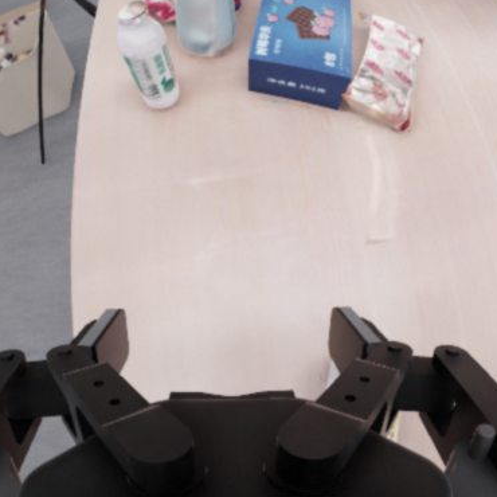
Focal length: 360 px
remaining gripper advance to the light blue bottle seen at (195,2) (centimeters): 19.4
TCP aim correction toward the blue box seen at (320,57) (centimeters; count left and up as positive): -8.9, 17.9
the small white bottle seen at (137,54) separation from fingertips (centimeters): 23.9
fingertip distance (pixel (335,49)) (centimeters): 29.3
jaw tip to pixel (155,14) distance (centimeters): 39.7
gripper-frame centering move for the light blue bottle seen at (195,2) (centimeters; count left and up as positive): 2.9, 23.6
